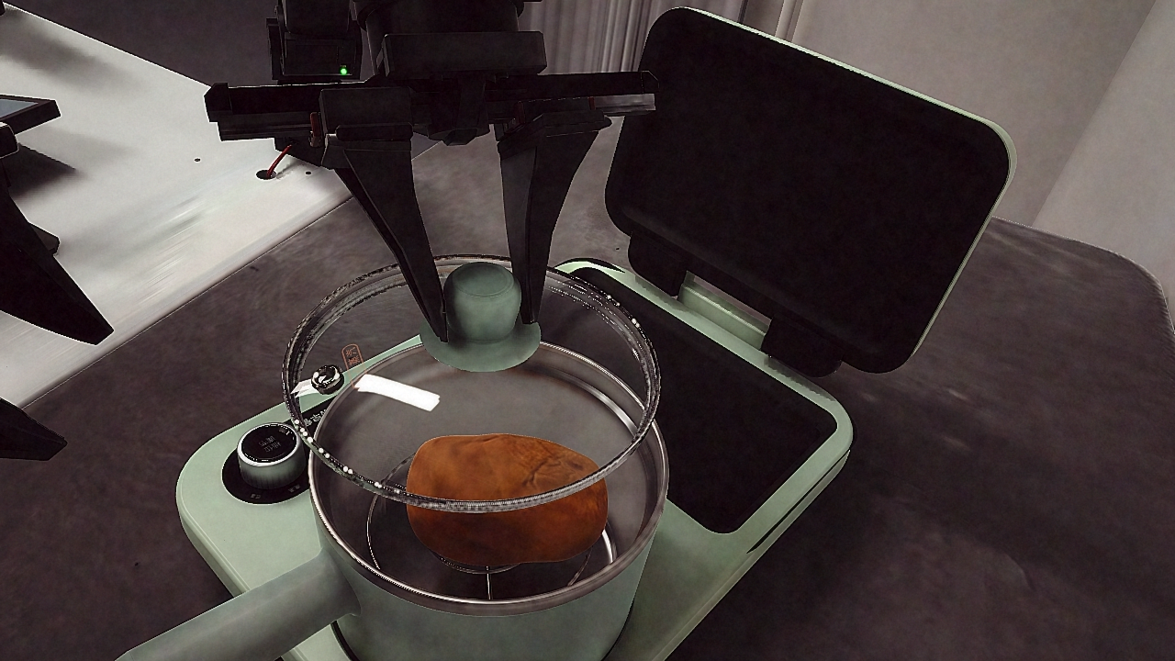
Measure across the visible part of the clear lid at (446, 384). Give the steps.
Physical size ≈ 15.2 cm
Edge pixels: (282, 384), (660, 384)
Apparent size = 660 - 282 = 378 px
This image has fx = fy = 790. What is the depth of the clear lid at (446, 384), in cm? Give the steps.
Depth = focal length × physical size / apparent size = 790 × 15.2 / 378 = 31.8 cm
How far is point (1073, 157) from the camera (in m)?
1.42
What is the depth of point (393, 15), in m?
0.28
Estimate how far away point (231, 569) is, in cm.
38.3
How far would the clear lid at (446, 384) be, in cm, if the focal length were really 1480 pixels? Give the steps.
Depth = focal length × physical size / apparent size = 1480 × 15.2 / 378 = 59.5 cm
